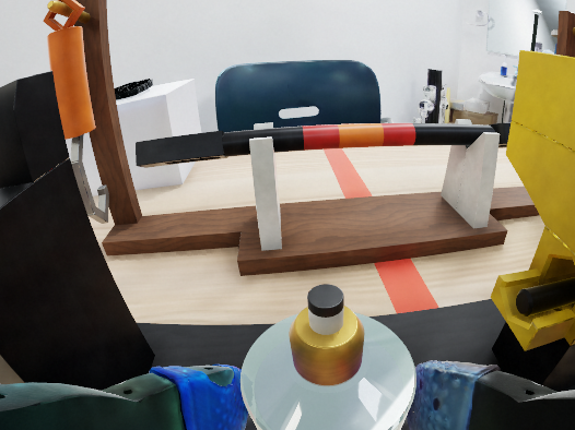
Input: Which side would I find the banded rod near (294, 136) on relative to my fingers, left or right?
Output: Confirmed: left.
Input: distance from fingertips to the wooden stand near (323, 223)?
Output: My estimate: 0.102 m.
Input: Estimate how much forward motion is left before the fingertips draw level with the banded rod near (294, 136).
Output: 0.059 m or so.
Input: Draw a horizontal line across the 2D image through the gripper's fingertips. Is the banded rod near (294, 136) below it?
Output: No.
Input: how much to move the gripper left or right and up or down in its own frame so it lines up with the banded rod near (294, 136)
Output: The gripper should go 0.017 m to the left and 0.086 m up.
